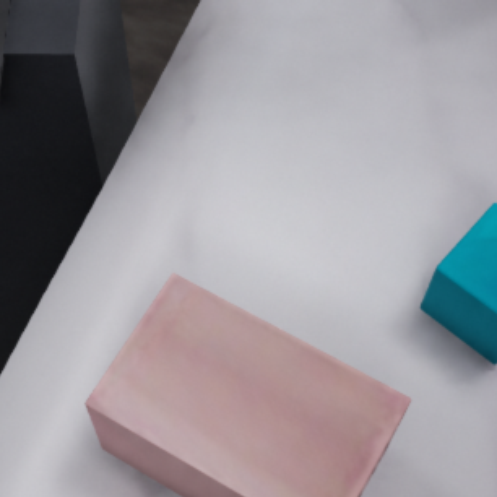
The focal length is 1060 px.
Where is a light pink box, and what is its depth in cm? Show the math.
Location: (218, 442)
Opposite edges: (118, 351), (365, 488)
Span in pixels = sqrt((365 - 118)**2 + (488 - 351)**2) = 282 px
True span ~ 9.9 cm
Depth = focal length * true span / span in pixels = 1060 * 9.9 / 282 = 37.2 cm
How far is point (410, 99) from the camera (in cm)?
48.5
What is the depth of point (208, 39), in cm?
52.2
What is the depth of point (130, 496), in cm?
42.0
